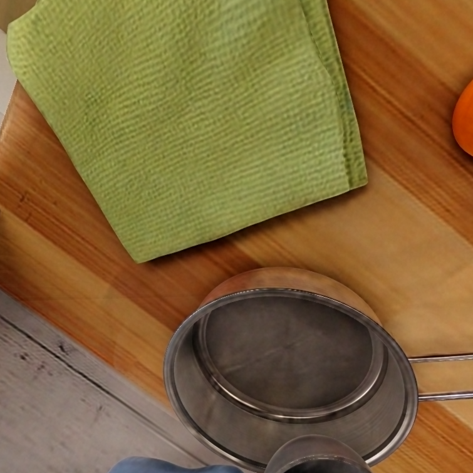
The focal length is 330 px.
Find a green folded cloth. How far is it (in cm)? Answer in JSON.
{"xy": [184, 19], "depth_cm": 10.3}
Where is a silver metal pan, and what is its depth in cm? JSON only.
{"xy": [276, 374], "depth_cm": 16.0}
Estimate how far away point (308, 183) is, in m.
0.115
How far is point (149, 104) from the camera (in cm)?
11.7
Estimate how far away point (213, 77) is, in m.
0.109
